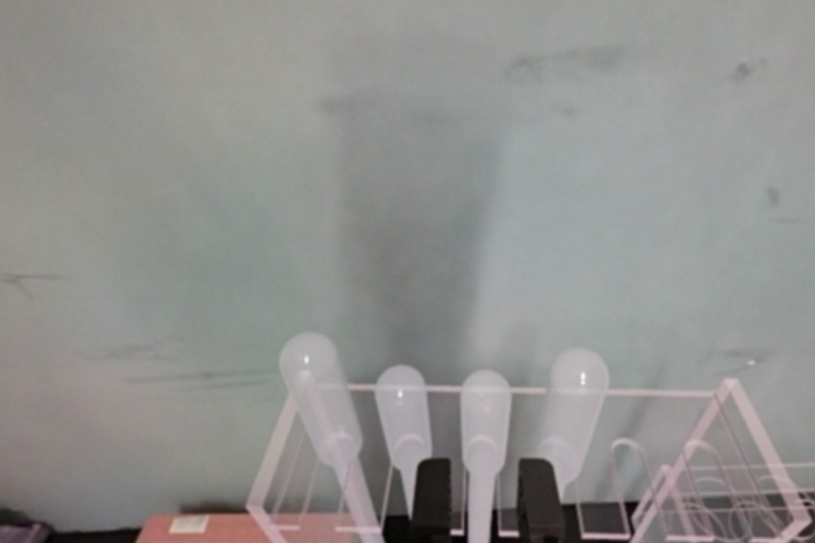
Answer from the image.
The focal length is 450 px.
Side of the long plastic dropper near <338, 432> with respect to the end effector: left or right?
1. right 2. left
-> 2
In the gripper's own frame, what is the left/right and up/down move toward point <578, 290>?
1. right 3.8 cm / up 2.1 cm 2. left 3.8 cm / down 2.1 cm 3. right 3.8 cm / down 2.1 cm 4. left 3.8 cm / up 2.1 cm
-> 1
Please report the distance between the fingertips and the short plastic dropper near <477, 448>. Report lengths in centimeters.
-> 1.3 cm
